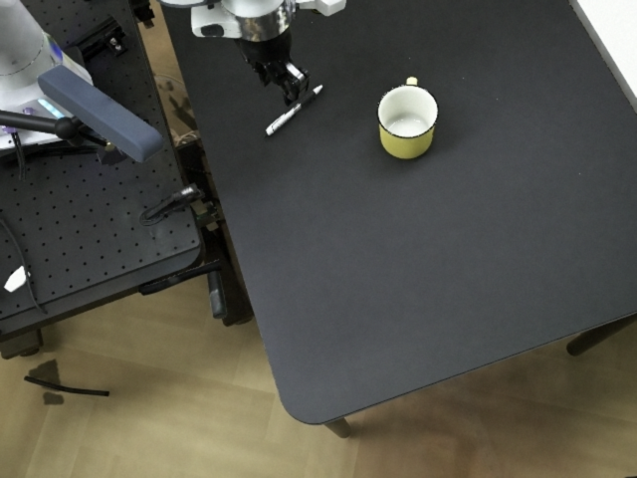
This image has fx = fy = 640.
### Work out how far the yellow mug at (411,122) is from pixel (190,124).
1.08m

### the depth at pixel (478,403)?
1.62m

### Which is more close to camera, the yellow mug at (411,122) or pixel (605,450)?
The yellow mug at (411,122)

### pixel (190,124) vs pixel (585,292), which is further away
Pixel (190,124)

